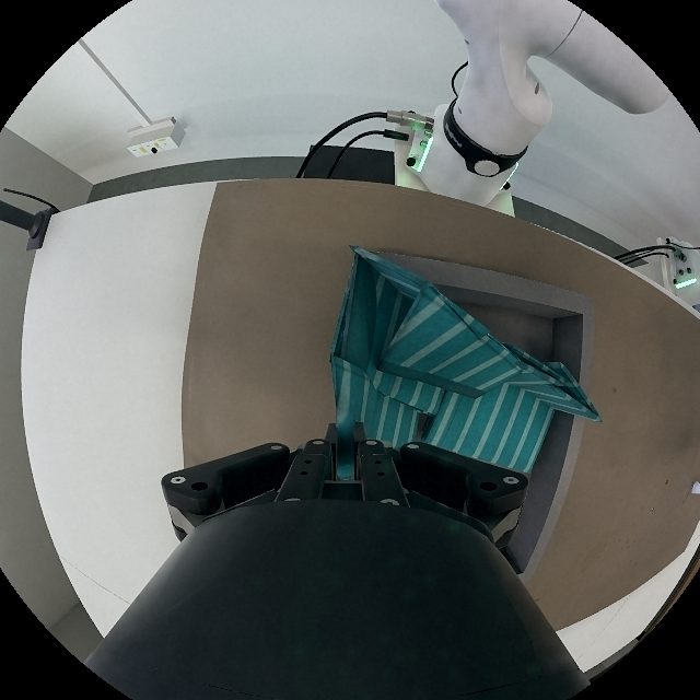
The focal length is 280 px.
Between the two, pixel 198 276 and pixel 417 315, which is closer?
pixel 417 315

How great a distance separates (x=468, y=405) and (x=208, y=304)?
0.302 metres

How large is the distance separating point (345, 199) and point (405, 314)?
0.163 meters

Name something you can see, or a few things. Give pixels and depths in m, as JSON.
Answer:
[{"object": "polo shirt", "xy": [470, 374], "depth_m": 0.208}]

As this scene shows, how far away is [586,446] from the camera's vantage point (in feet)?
0.978

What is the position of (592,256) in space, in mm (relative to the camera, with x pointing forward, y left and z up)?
(298, -361, 139)

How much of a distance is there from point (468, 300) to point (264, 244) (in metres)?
0.233

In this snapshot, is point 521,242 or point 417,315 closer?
point 417,315

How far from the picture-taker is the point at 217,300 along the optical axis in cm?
29.5

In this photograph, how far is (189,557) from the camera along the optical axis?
26 millimetres

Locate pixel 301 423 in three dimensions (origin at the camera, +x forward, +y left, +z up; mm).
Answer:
(296, 52, -79)

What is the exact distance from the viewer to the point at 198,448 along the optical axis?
0.294 m

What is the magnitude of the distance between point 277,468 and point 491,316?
10.93 inches

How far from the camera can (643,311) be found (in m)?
0.299

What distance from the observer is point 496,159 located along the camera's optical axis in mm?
269

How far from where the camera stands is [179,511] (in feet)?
0.234

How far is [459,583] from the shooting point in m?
0.022

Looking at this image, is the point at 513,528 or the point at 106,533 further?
the point at 106,533
